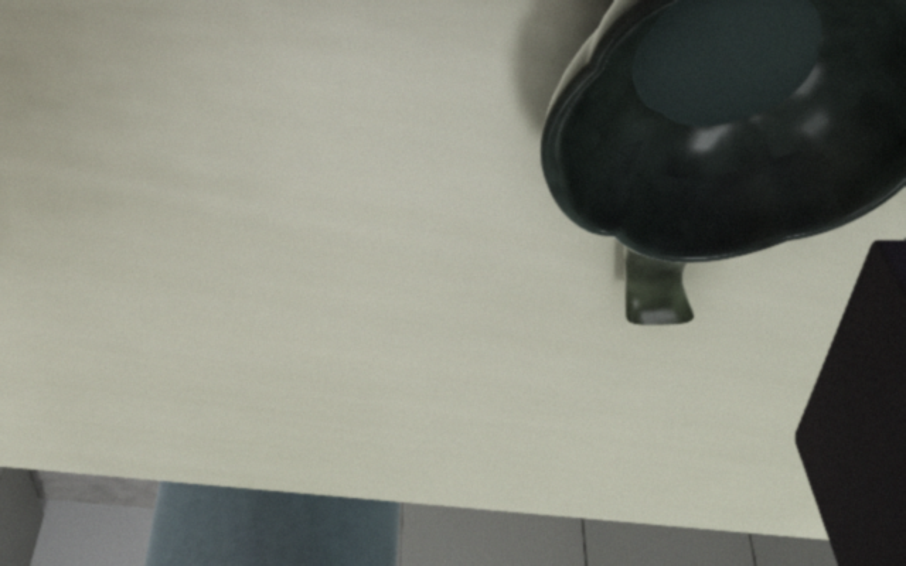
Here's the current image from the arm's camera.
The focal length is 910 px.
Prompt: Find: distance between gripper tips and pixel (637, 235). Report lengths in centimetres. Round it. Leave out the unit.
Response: 10

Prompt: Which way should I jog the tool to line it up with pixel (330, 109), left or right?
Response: left

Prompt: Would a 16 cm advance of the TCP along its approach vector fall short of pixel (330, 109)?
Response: No

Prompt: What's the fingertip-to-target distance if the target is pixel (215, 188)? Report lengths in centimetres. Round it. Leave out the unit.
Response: 12

